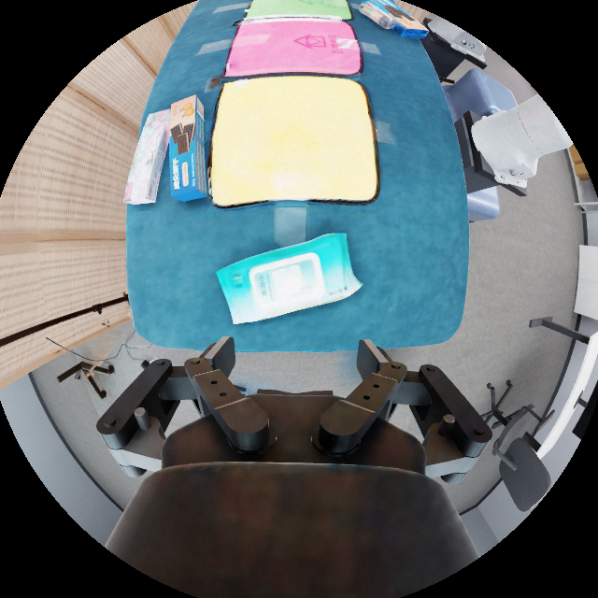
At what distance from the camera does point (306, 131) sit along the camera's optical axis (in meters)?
0.30

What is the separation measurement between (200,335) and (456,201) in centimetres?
56.7

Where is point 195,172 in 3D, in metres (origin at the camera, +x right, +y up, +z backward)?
(-0.161, 0.198, -0.274)

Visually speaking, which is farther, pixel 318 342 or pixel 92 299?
pixel 92 299

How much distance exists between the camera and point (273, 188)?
1.054 ft

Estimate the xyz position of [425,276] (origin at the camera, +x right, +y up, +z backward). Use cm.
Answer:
(23.5, 4.3, -35.6)

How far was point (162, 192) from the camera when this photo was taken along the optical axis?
317 millimetres

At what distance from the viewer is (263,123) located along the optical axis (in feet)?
0.97

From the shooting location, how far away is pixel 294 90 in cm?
27.8

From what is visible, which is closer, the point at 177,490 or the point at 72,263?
the point at 177,490

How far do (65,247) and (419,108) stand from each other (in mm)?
1217

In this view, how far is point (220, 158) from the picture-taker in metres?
0.31

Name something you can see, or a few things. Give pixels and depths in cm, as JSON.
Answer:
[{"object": "pink towel", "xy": [247, 63], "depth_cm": 25.6}, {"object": "teal wet wipes pack", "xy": [288, 267], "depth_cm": 30.2}, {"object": "yellow towel", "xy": [311, 139], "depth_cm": 30.3}, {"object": "pink floral box", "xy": [155, 152], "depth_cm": 27.0}]

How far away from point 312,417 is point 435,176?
457 mm

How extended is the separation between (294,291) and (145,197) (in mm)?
314

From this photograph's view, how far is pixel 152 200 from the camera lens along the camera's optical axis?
31.0cm

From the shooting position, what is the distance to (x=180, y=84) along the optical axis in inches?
10.29

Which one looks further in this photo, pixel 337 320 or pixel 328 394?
pixel 337 320
